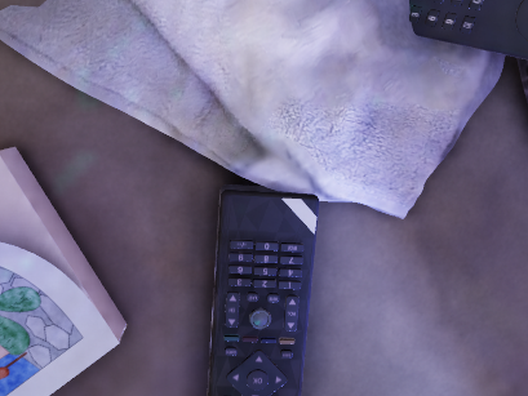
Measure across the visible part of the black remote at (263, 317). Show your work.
Physical size ≈ 5.5 cm
Opposite edges: (211, 314), (308, 321)
Size in the image = √((308 - 211)² + (321 - 314)²) = 97 px
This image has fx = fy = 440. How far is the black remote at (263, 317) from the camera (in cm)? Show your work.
Distance = focal length · physical size / size in the image = 440 · 5.5 / 97 = 24.9 cm
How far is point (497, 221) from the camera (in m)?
0.283
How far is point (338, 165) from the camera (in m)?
0.246
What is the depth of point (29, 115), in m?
0.261
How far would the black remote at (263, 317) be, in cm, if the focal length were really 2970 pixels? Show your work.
Distance = focal length · physical size / size in the image = 2970 · 5.5 / 97 = 168.4 cm
